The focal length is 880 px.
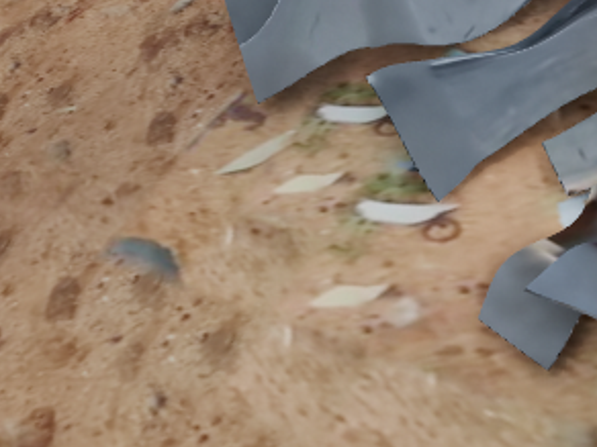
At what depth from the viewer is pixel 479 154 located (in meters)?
0.612

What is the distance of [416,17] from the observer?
2.298ft

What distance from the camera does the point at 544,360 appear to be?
0.495 metres

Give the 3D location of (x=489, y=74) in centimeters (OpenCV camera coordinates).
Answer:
(13.0, -10.2, 64.6)

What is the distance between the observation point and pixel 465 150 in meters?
0.616

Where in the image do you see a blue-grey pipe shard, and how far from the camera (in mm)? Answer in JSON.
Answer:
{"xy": [534, 80], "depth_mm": 632}

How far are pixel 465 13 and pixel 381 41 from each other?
73mm

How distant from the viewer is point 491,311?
526 mm

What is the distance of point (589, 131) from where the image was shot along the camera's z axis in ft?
1.962

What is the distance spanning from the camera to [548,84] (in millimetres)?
628

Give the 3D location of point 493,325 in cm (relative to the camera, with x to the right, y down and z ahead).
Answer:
(11.1, 6.0, 52.0)

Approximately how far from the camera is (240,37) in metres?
0.753
